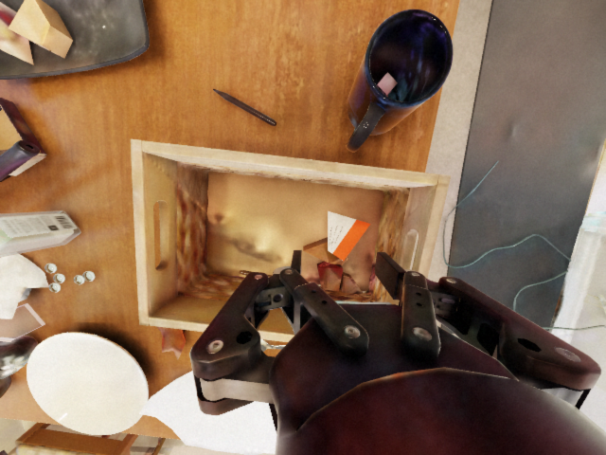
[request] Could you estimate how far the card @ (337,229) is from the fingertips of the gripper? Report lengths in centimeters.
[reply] 11.0
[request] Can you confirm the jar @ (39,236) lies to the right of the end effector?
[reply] No
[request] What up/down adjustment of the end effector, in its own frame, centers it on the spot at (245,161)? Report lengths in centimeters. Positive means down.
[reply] -8.6
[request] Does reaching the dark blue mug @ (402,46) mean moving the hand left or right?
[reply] right
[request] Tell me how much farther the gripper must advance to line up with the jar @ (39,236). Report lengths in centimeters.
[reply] 8.9
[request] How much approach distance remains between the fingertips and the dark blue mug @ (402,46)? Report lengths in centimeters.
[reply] 9.6
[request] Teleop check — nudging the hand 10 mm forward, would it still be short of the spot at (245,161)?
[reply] Yes
